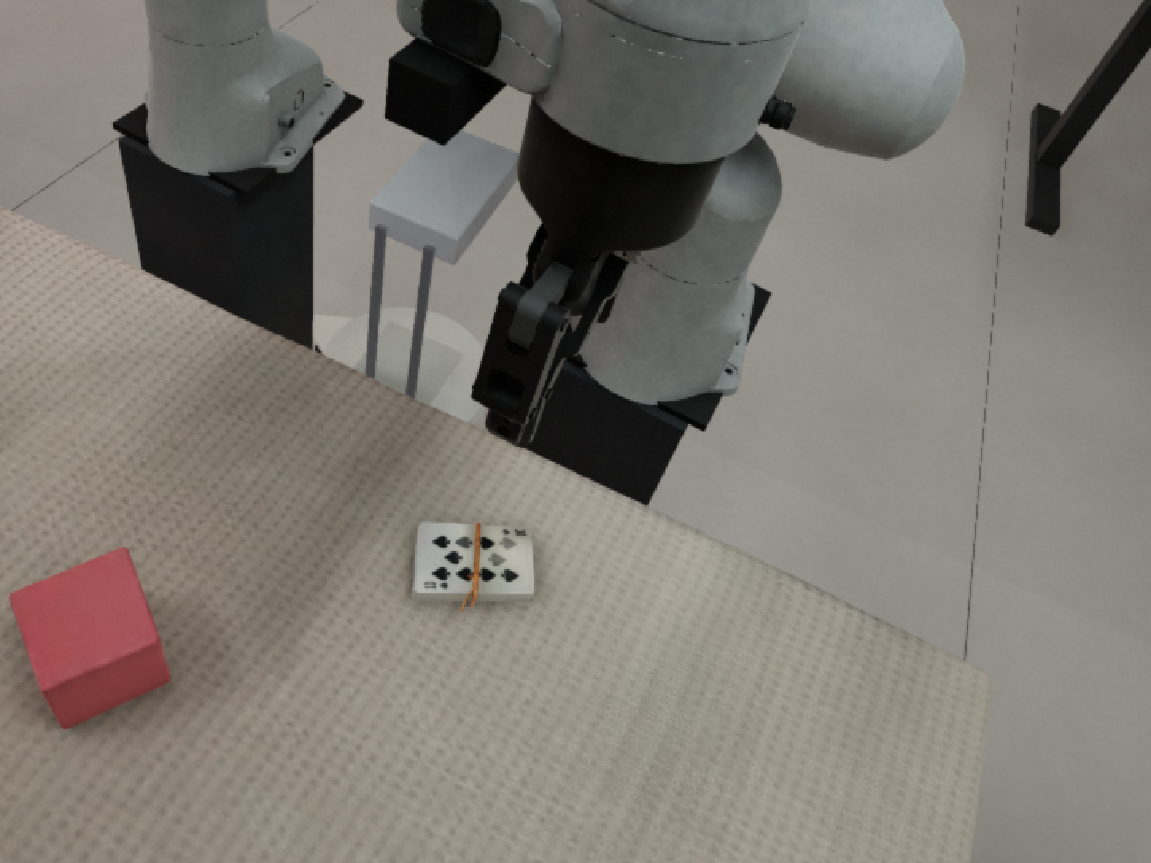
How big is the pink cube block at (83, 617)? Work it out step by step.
Actual size ≈ 9.3 cm
Opposite edges: (64, 570), (118, 705)
Apparent size = √((118 − 64)² + (705 − 570)²) = 145 px
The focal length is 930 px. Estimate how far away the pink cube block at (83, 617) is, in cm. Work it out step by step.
Depth = focal length × actual size ÷ apparent size = 930 × 9.3 ÷ 145 = 59.6 cm
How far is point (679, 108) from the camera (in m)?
0.290
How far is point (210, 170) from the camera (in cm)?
93.5
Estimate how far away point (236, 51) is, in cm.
86.5
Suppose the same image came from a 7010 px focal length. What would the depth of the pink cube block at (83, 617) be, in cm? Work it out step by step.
Depth = focal length × actual size ÷ apparent size = 7010 × 9.3 ÷ 145 = 449.6 cm
